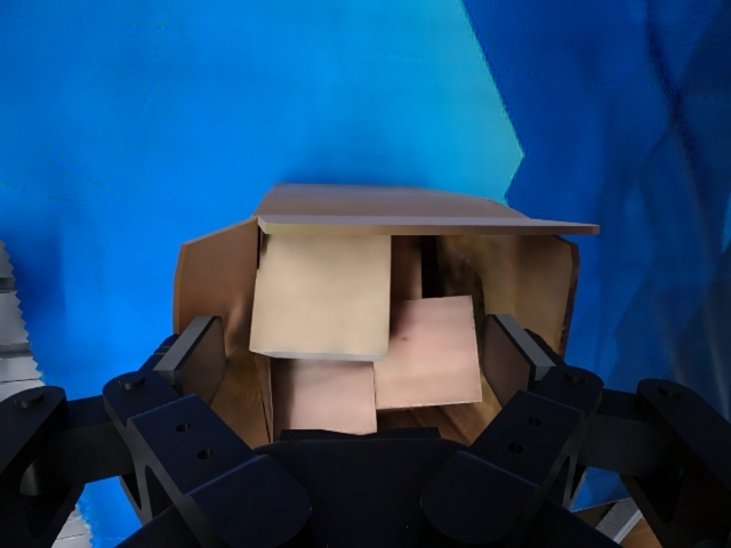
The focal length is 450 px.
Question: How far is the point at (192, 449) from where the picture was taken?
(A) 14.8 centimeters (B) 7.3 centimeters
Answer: B

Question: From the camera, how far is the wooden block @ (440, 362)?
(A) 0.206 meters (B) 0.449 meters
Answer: A

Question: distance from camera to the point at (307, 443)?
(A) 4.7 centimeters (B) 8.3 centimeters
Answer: B

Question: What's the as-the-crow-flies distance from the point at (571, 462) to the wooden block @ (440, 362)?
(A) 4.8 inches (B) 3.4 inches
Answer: A

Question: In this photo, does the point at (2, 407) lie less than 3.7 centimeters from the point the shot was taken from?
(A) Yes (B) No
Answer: B

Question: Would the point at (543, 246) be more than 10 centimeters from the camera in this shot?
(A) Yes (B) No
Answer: A

